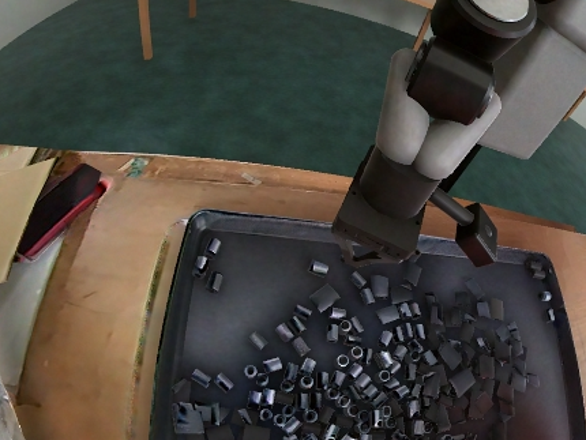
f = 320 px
How far does the camera sit from the spot at [274, 380]? Tell me briefly.
31.0 cm or so.
The spot at [262, 313] from the black tray at [262, 303], distance? Tell me briefly.
I get 1.3 cm.
Is the spot at [255, 343] farther from the camera than the spot at [201, 418]? Return a boolean.
true
Am I right that the spot at [262, 313] is closer to the camera than the spot at [466, 232], or not? Return a boolean.
false
The spot at [203, 313] further away than the spot at [244, 228]? Return a boolean.
false
